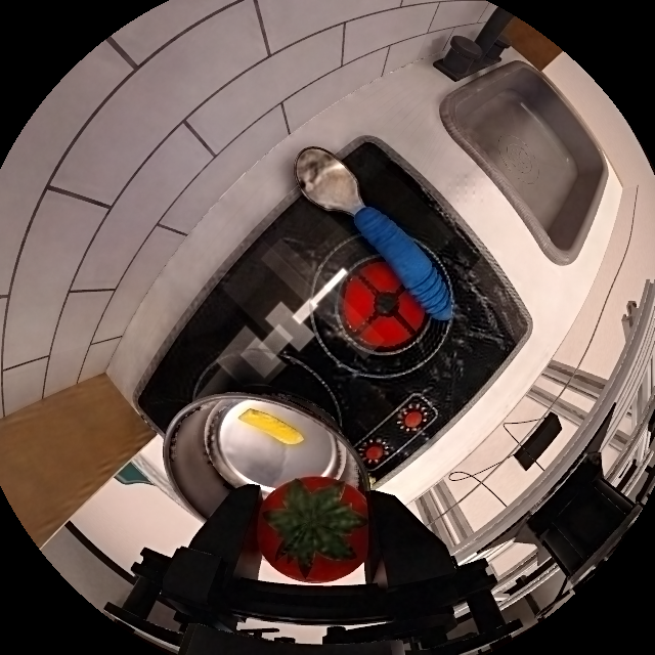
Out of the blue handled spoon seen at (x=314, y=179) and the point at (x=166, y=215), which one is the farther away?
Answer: The blue handled spoon seen at (x=314, y=179), I'd say.
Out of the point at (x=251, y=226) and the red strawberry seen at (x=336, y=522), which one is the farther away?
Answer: The point at (x=251, y=226), I'd say.
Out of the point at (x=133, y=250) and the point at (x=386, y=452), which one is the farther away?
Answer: The point at (x=386, y=452), I'd say.
